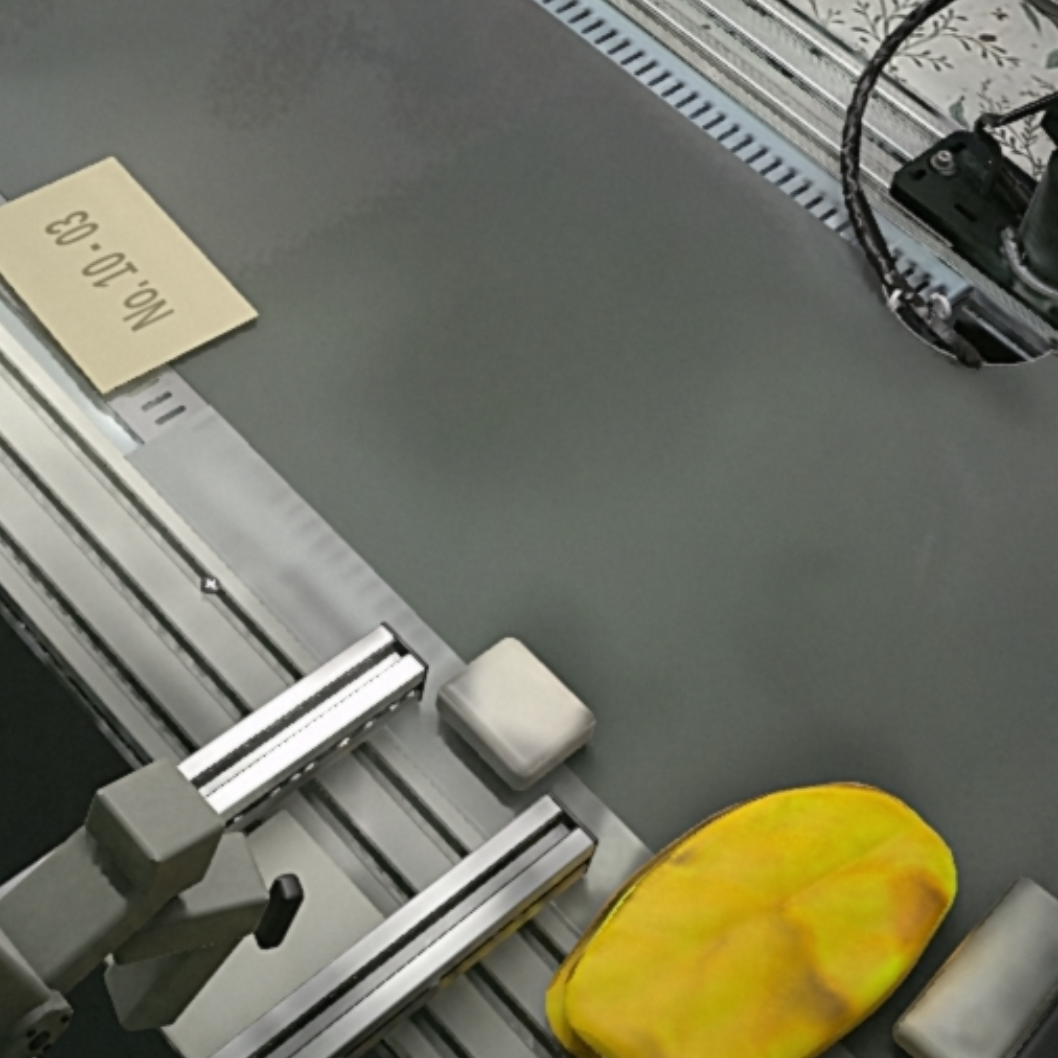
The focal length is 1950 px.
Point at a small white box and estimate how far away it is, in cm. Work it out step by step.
Location: (517, 699)
Edges: (467, 665), (563, 760)
Size in pixels = sqrt((563 - 467)^2 + (760 - 665)^2) = 135 px
Physical size: about 5.9 cm
Distance from the camera = focal length * physical size / size in pixels = 1950 * 5.9 / 135 = 85.2 cm
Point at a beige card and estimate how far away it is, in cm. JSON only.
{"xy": [124, 243], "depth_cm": 101.8}
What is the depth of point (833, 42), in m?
1.175
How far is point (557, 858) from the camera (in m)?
0.797
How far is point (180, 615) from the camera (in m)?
0.891
